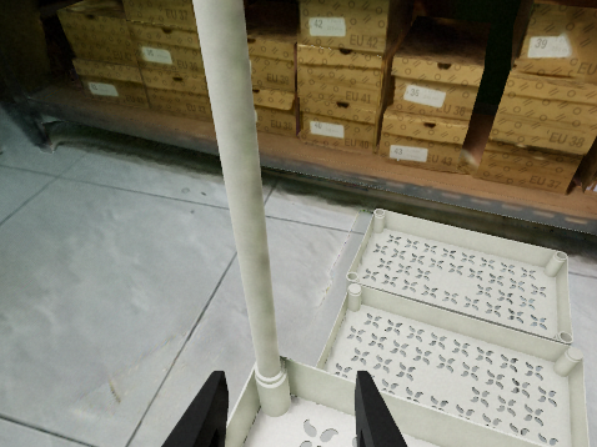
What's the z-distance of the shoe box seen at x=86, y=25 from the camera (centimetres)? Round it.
93
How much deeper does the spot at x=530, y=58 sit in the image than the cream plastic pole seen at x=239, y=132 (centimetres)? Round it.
48
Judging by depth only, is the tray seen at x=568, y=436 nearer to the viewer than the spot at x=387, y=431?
nope
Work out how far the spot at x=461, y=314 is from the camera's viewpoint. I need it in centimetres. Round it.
63
